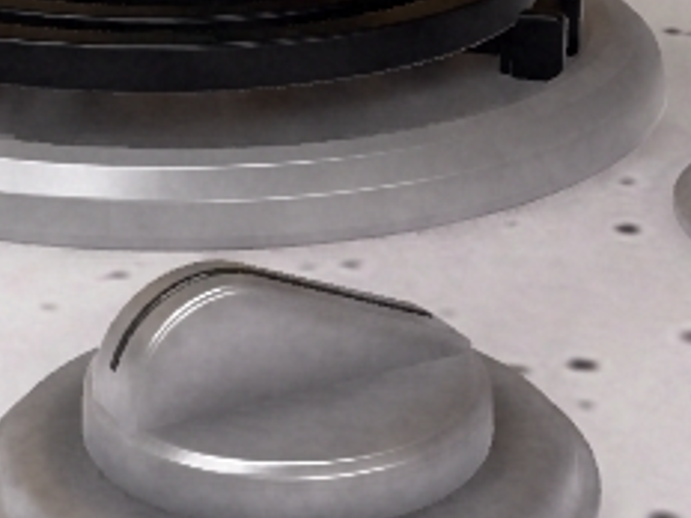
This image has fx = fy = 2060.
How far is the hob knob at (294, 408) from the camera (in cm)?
17.8
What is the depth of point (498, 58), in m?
0.284
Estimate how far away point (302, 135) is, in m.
0.259
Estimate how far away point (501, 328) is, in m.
0.220
